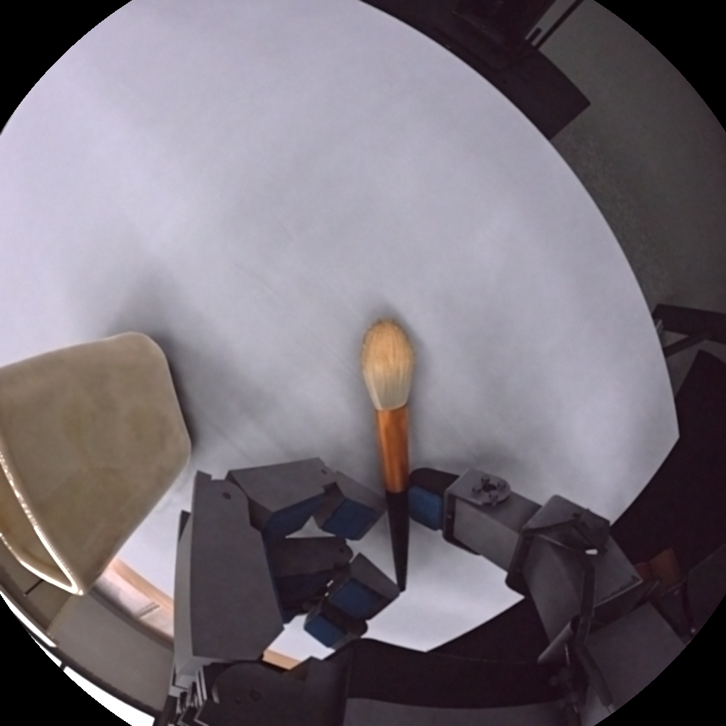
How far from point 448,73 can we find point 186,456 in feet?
0.865

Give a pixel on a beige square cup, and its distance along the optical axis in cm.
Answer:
(73, 436), 6.2 cm

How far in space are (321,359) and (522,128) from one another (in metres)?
0.180

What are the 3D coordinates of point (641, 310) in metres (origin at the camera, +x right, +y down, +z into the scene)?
(0.203, -0.038, 0.146)

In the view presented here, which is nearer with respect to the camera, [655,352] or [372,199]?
[372,199]

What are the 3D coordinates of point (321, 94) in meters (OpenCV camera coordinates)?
(-0.022, -0.144, 0.112)

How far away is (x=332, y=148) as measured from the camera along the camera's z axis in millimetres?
121

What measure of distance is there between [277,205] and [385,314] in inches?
2.98

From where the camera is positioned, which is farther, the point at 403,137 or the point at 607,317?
the point at 607,317

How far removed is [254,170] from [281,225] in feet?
0.116

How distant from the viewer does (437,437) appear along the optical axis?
156mm

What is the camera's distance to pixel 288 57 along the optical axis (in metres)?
0.103

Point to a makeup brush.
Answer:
(383, 352)

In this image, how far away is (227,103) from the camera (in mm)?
109

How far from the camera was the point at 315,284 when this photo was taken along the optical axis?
136mm

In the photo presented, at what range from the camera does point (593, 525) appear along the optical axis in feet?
0.230

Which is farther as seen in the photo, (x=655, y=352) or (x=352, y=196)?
(x=655, y=352)

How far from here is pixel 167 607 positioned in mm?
224

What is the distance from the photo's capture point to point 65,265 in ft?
0.397
